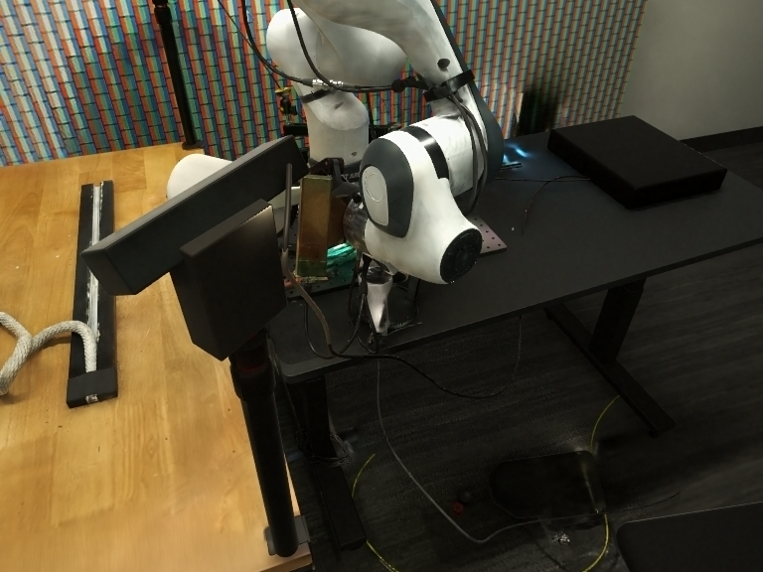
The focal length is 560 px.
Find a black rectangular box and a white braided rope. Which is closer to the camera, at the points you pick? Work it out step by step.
Black rectangular box: pixel (615, 146), depth ≈ 139.1 cm
White braided rope: pixel (23, 343), depth ≈ 85.6 cm
Comparison: 85.6 < 139.1
Answer: white braided rope
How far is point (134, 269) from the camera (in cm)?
33.5
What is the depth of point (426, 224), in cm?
61.3
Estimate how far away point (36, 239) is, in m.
1.179
